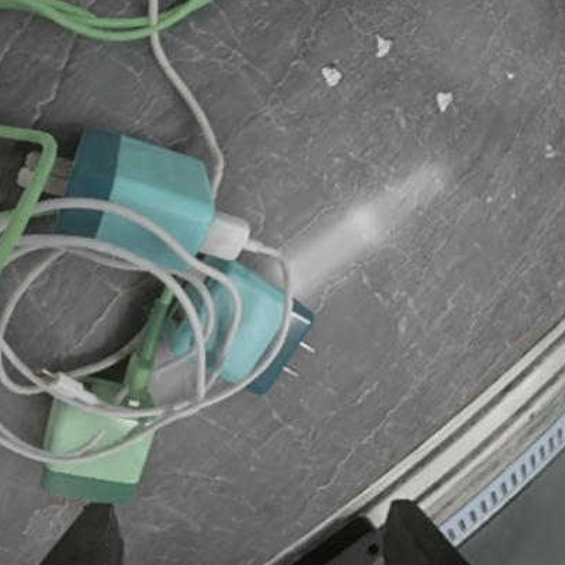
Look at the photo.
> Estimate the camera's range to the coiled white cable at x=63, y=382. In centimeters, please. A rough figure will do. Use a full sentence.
The camera sees the coiled white cable at x=63, y=382 at a depth of 15 cm.
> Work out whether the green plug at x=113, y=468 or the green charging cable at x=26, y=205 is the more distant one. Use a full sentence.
Looking at the green plug at x=113, y=468 and the green charging cable at x=26, y=205, the one further back is the green plug.
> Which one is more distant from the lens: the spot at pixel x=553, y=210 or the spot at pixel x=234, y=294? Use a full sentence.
From the camera's viewpoint, the farther of the spot at pixel x=553, y=210 and the spot at pixel x=234, y=294 is the spot at pixel x=553, y=210.
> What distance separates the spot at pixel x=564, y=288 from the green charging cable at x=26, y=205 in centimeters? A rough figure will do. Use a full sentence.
Taking depth into account, the spot at pixel x=564, y=288 and the green charging cable at x=26, y=205 are 31 cm apart.
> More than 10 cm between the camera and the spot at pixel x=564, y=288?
yes
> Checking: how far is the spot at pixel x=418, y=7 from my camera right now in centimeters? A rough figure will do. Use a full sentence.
The spot at pixel x=418, y=7 appears at a camera distance of 20 cm.
